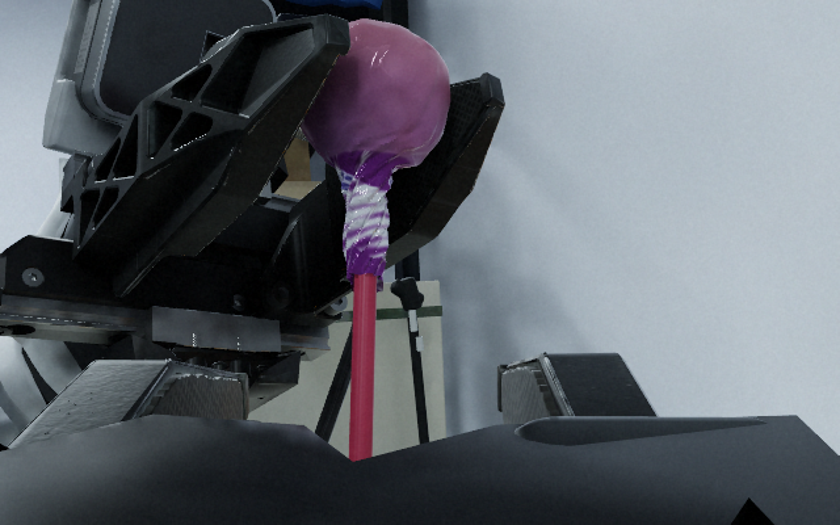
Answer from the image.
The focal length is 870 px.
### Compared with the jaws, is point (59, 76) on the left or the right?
left

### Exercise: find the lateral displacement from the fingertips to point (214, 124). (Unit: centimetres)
left: 2.7

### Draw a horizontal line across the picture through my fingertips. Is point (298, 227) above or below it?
above

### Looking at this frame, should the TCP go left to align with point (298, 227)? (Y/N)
Y

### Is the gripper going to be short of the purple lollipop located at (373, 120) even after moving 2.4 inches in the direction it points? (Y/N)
N

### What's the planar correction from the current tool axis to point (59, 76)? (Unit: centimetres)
left: 8.7, up: 3.3

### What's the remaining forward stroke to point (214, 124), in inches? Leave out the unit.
1.4

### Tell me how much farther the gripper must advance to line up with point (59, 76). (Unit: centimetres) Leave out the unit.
12.7

